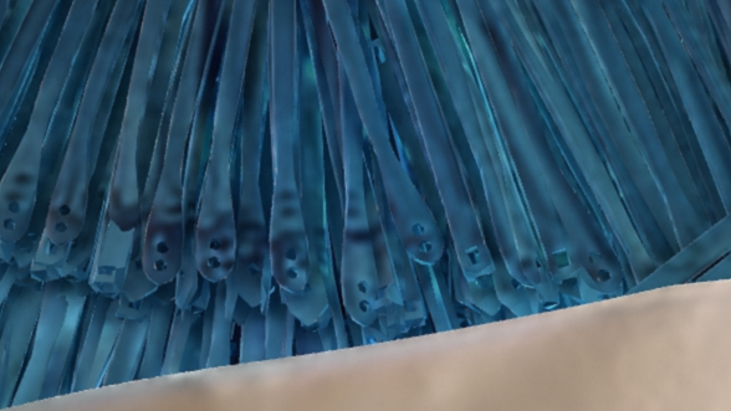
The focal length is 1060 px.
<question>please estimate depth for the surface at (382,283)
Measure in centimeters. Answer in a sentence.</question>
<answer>From the viewpoint of this photo, the surface at (382,283) is 29.1 centimeters away.</answer>
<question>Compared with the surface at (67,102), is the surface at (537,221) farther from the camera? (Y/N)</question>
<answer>N</answer>
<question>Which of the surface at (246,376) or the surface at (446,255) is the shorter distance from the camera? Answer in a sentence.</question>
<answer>For the surface at (246,376) versus the surface at (446,255), closer to the camera is the surface at (246,376).</answer>
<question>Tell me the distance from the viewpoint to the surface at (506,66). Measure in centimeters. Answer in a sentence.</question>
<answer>The surface at (506,66) lies at roughly 30.3 centimeters from the camera.</answer>
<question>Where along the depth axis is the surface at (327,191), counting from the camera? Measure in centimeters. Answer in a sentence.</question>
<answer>The range from the camera to the surface at (327,191) is 32.7 centimeters.</answer>
